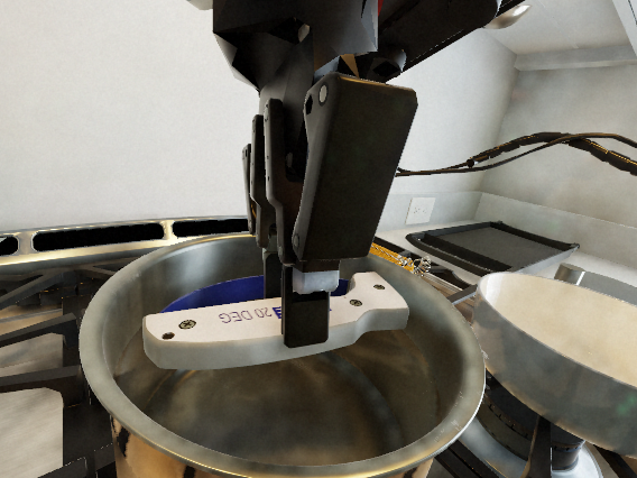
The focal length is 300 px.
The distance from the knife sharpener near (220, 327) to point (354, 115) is 104 mm.
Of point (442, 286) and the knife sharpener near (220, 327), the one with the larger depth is point (442, 286).
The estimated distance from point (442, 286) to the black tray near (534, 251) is 440 mm.
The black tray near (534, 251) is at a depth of 784 mm.
